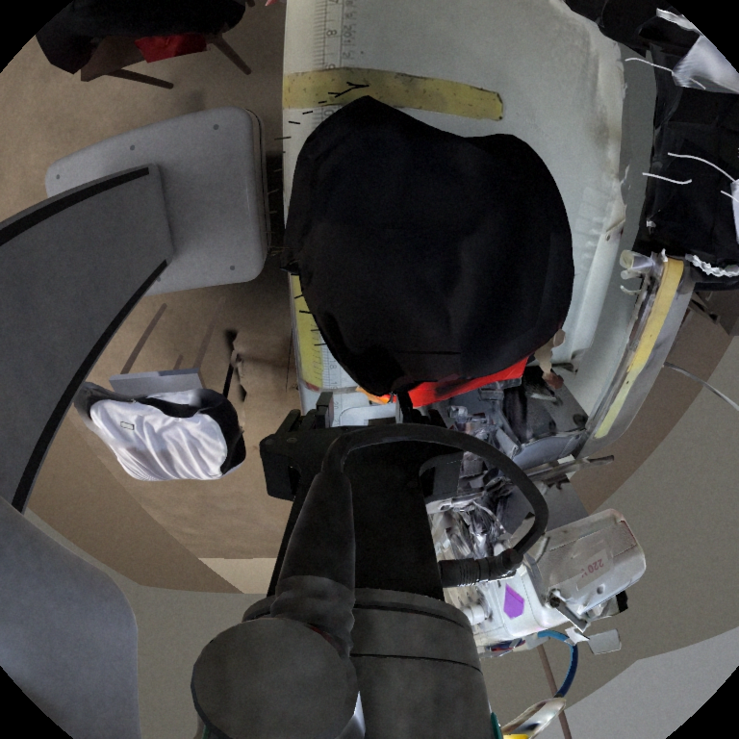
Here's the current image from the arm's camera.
Question: Between the spot at column 193, row 197 and the spot at column 91, row 608, which is at greater depth?
Answer: the spot at column 193, row 197

Question: Tell me the distance from the camera to the spot at column 513, row 445. In metres, please.
Answer: 0.257 m

Question: Not the pixel distance, the real one: how far is the spot at column 91, row 608 from the spot at column 557, row 486 in metres?
Answer: 0.382 m

Question: How much distance separates the camera from the spot at column 36, row 343 in metres?
Answer: 0.210 m

Question: The spot at column 557, row 486 is how far from the camera in metres?
Answer: 0.284 m

Question: checking depth order, the spot at column 401, row 285 or the spot at column 507, row 526 nearer the camera?
Answer: the spot at column 401, row 285

